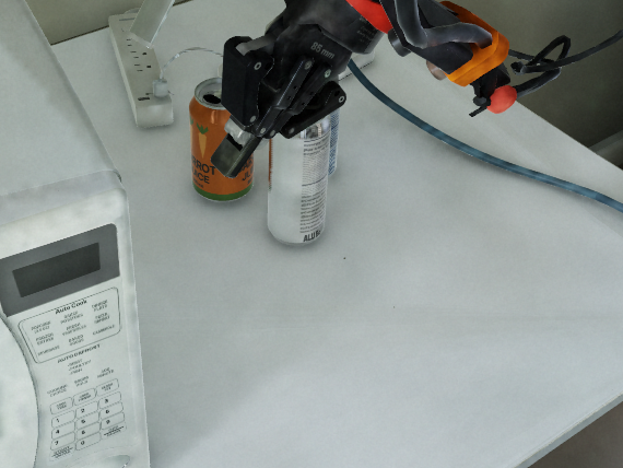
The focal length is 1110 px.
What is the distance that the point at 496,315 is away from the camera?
1.06m

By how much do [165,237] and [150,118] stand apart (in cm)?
19.1

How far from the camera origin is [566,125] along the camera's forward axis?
2298mm

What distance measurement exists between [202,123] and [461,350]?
1.109 feet

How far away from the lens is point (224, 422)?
95.1cm

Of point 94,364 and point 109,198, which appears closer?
point 109,198

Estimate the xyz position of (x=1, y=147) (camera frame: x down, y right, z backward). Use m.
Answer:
(-0.056, -0.200, -0.722)

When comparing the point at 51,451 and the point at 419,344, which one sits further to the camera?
the point at 419,344

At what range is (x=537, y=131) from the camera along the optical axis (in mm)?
1293

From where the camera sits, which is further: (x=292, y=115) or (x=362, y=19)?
(x=292, y=115)

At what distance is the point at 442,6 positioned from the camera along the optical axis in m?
0.73

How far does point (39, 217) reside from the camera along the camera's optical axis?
674 millimetres

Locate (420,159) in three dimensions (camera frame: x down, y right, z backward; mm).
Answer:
(-84, 122, -1244)

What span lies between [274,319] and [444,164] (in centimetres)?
31.0

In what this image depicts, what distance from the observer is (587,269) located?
111.7 cm

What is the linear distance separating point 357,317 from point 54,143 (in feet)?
1.35

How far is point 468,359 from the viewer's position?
3.339ft
